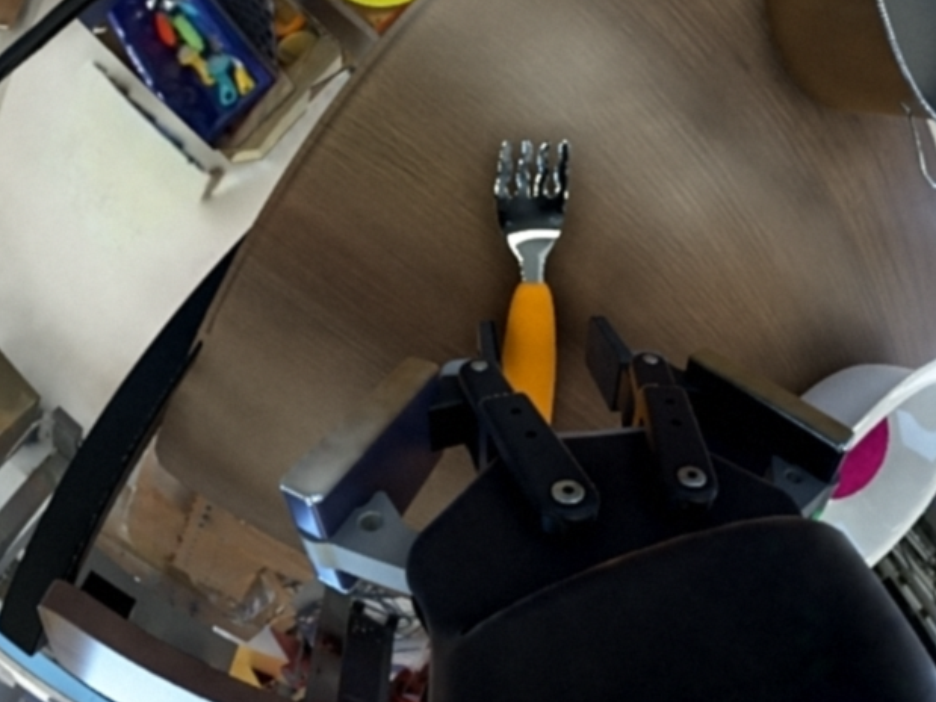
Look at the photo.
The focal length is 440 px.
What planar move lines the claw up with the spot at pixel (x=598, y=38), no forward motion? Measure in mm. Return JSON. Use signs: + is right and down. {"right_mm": 20, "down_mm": -118}
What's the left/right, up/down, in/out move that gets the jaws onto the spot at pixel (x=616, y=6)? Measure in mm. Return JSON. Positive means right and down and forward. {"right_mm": 27, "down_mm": -132, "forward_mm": 9}
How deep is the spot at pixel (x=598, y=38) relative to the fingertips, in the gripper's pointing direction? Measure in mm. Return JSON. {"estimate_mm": 8}
